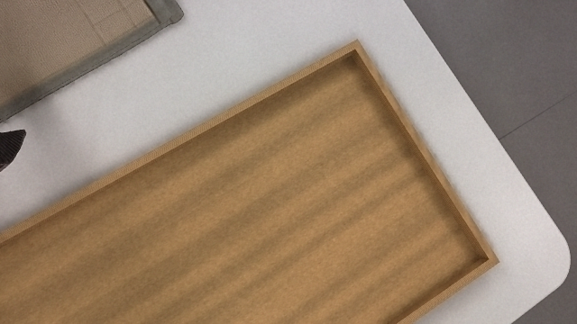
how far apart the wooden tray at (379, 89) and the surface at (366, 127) Roughly 1.6 inches.
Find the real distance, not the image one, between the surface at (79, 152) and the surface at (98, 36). The distance is about 4.6 inches.
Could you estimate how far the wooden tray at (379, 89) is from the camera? About 19.4 inches from the camera.
